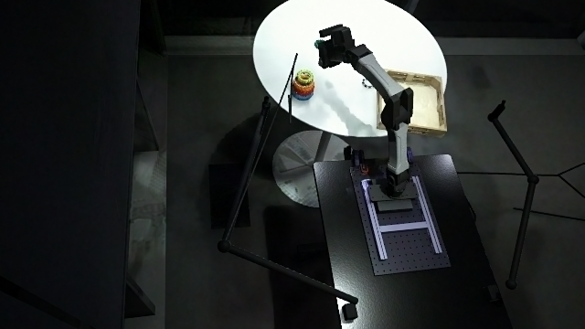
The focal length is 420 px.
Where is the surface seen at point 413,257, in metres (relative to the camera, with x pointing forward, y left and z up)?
(1.604, -0.462, -0.354)

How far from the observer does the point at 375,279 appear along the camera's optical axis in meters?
1.559

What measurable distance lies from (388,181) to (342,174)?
23.7 cm

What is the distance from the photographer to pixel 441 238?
5.434ft

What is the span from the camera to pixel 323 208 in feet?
5.503

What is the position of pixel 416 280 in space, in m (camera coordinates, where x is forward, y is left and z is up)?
(1.574, -0.464, -0.433)

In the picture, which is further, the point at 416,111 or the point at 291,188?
the point at 291,188

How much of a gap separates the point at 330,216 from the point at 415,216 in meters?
0.346

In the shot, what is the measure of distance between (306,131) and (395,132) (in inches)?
62.80

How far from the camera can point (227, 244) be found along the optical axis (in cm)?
114.8

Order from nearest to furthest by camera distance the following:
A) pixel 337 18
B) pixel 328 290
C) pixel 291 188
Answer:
pixel 328 290
pixel 337 18
pixel 291 188

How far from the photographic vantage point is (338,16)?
209.3cm

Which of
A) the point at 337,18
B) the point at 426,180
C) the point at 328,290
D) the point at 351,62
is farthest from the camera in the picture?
the point at 337,18

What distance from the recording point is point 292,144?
2.934 meters

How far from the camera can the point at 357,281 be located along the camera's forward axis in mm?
1547

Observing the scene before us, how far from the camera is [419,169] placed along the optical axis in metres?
1.803

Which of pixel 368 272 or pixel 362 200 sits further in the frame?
pixel 362 200

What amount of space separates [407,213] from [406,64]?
0.726 meters

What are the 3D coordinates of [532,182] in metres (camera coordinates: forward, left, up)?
(1.465, -0.837, -0.062)

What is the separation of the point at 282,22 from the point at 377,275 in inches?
49.33

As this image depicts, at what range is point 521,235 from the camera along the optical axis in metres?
1.442

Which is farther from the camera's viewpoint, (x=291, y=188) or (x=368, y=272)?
(x=291, y=188)

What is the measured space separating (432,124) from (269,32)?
34.14 inches
